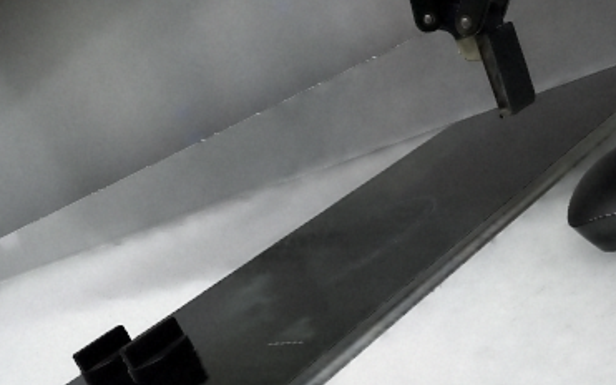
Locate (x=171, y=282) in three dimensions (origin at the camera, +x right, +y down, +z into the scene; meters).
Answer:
(-0.135, 0.090, 0.850)

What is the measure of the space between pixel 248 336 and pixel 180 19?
0.85m

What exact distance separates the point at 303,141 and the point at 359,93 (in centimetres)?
14.6

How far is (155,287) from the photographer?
87.3cm

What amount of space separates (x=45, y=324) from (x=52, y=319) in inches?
0.57

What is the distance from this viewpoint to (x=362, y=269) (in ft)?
1.61

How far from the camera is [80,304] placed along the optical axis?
104.3 centimetres

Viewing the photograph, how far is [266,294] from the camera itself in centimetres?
55.5

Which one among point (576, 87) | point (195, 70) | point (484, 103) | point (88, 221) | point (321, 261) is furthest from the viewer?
point (88, 221)

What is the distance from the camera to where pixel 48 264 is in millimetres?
2005

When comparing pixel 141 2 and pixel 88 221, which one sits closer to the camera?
pixel 141 2

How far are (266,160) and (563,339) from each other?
0.96m

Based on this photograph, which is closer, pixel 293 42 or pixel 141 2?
pixel 293 42

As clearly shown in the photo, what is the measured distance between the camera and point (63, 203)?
1830 mm

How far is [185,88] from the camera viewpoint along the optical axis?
4.333ft

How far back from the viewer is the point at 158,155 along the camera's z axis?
4.812ft

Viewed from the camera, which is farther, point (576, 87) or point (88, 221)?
point (88, 221)

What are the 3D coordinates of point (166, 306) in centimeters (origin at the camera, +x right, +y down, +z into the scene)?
(-12.2, 9.9, 74.1)

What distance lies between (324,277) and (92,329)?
14.98 inches

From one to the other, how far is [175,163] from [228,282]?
0.78 metres

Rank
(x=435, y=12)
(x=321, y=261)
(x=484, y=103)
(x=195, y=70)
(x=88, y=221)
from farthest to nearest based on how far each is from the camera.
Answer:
(x=88, y=221) → (x=195, y=70) → (x=484, y=103) → (x=321, y=261) → (x=435, y=12)

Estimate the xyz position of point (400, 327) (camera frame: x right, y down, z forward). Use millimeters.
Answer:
(43, 63, 388)

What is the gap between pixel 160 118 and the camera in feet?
4.62
